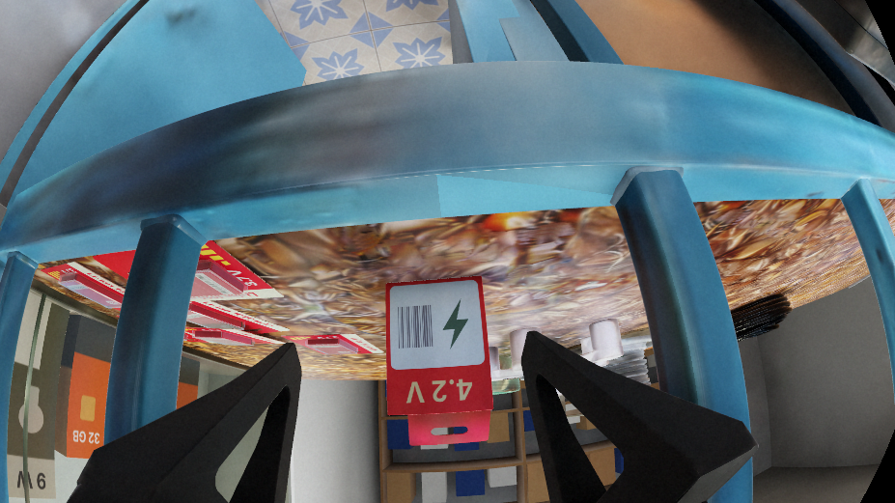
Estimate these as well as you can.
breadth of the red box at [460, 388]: 5.5 centimeters.
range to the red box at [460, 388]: 17.3 centimeters.
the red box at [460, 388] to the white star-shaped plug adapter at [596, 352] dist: 23.1 centimeters.
